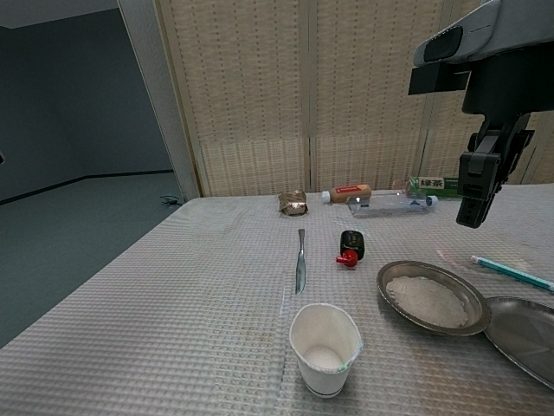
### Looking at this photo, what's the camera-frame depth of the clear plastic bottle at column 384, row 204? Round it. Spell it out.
Fifty-six centimetres

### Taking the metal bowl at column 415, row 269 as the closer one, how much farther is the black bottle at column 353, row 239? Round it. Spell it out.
Nine centimetres

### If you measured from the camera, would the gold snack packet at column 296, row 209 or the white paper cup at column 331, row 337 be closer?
The white paper cup

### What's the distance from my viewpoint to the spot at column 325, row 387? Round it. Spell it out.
Twenty-one centimetres

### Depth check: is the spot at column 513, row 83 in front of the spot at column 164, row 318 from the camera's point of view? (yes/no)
Yes

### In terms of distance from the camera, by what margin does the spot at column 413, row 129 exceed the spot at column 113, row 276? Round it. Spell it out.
Thirty-five centimetres

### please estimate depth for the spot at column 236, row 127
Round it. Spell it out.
Seventy-seven centimetres

